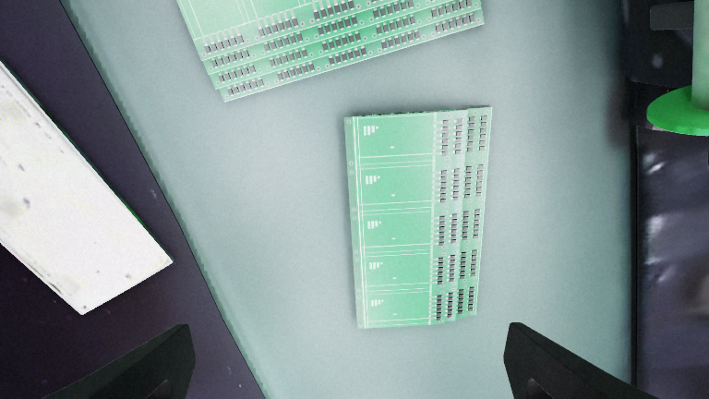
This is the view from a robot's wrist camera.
Determine whether the white sheet at 54,224 or the spot at pixel 360,357 is closer to the camera. Answer in a sentence.
=> That's the white sheet at 54,224.
The spot at pixel 66,127 or the spot at pixel 677,284: which one is farther away from the camera? Tell me briefly.
=> Looks like the spot at pixel 677,284.
Which is further into the scene, the green circuit board at 474,281 or the spot at pixel 583,18? Answer in a sentence.
=> My answer is the green circuit board at 474,281.
